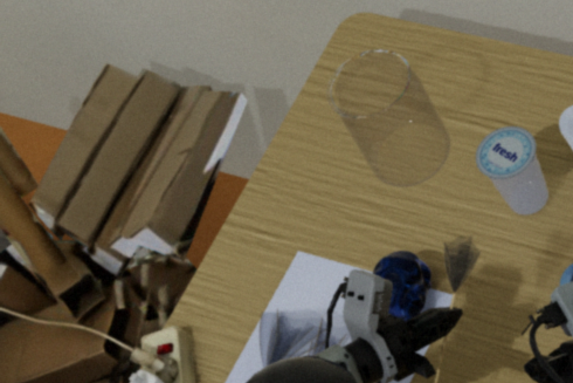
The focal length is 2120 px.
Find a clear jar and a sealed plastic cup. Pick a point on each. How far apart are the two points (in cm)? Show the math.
Clear jar: at (416, 138), depth ≈ 246.2 cm
Sealed plastic cup: at (518, 155), depth ≈ 237.6 cm
Gap across the image ≈ 11.5 cm
Depth gap = 246.2 - 237.6 = 8.6 cm
Straight-line distance = √(gap across the image² + depth gap²) = √(11.5² + 8.6²) = 14.4 cm
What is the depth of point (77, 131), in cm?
317.3
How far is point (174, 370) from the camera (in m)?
2.457
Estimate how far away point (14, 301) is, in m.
3.250
